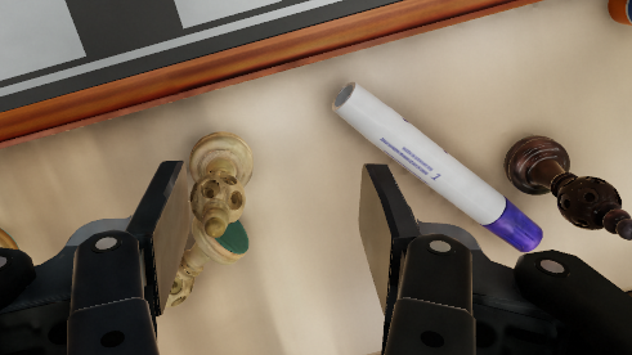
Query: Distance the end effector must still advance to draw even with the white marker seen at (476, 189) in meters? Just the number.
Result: 0.077
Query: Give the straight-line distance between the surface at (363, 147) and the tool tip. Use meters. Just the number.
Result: 0.105
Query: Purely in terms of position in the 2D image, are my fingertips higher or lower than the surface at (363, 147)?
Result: lower
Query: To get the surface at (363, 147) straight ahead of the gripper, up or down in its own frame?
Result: down
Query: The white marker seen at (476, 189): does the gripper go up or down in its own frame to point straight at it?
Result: down
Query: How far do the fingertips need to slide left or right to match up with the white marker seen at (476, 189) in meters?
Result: right: 0.090
